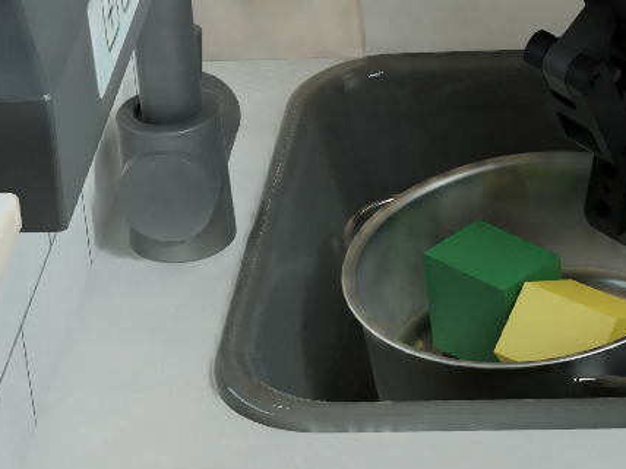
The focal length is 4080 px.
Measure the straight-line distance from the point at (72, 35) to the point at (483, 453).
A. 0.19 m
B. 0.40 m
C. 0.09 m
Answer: B
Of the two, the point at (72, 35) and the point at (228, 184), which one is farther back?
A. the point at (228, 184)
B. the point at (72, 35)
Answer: A
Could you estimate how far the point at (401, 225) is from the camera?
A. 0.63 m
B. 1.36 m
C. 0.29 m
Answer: B
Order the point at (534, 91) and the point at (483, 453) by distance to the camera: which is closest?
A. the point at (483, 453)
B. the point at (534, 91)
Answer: A
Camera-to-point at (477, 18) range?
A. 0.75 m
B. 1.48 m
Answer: B
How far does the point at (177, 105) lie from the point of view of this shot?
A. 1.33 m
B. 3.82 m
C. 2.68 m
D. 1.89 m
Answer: A
